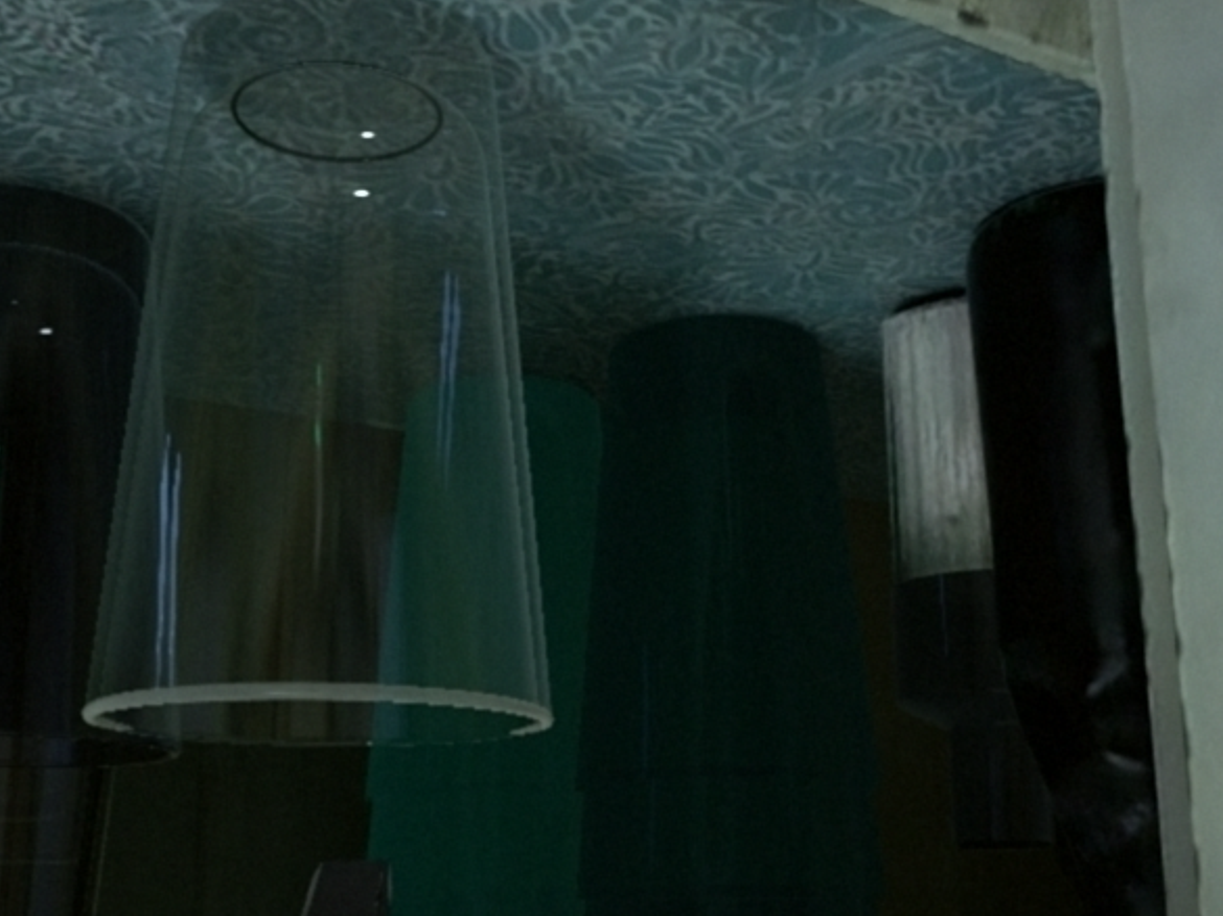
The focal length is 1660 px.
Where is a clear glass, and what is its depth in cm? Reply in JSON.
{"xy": [337, 216], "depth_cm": 29.6}
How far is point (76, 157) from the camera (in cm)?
38.8
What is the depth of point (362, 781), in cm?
57.4
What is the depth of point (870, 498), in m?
0.711
